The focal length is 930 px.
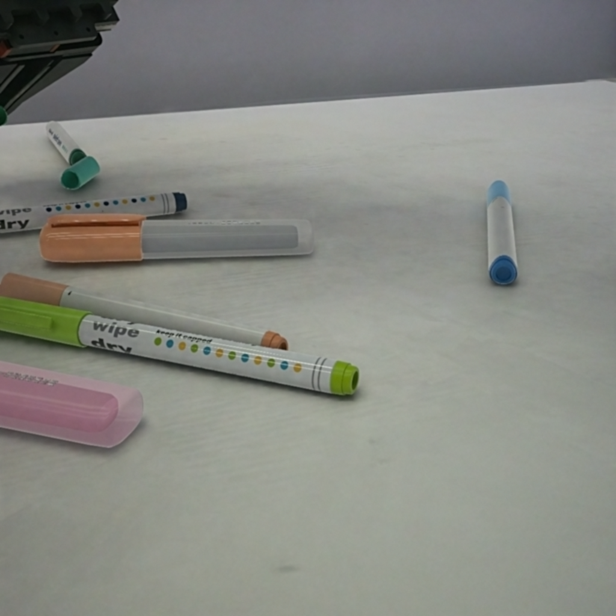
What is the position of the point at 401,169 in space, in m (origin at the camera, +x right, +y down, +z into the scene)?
(0.057, -0.084, 0.570)

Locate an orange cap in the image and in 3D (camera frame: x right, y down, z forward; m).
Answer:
(92, 228), at (-0.095, -0.035, 0.410)

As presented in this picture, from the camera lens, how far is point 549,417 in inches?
11.34

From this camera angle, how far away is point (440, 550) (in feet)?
0.75

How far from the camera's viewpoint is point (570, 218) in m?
0.48

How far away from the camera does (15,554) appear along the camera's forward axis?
8.92 inches

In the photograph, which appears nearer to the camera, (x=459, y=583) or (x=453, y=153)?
(x=459, y=583)

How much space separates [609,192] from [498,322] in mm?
204

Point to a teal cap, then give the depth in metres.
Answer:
(79,171), 0.527 metres

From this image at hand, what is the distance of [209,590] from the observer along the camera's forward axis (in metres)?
0.21

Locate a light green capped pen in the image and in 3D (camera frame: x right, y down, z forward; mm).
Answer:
[264,358], at (-14, 17, 304)

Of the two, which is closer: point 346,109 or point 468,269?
point 468,269

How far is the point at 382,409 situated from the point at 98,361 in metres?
0.10

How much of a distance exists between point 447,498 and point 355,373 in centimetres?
6.4

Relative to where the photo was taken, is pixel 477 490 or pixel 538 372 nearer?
pixel 477 490

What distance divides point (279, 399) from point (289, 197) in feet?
0.77

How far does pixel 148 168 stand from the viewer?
573 millimetres

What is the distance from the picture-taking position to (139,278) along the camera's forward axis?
399mm

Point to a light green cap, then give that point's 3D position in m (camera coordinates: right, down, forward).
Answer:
(30, 314), at (-0.099, 0.002, 0.332)

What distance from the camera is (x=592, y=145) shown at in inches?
24.80

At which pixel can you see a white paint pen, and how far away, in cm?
(72, 150), 57.1 cm

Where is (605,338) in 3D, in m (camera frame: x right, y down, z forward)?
(0.109, 0.011, 0.342)
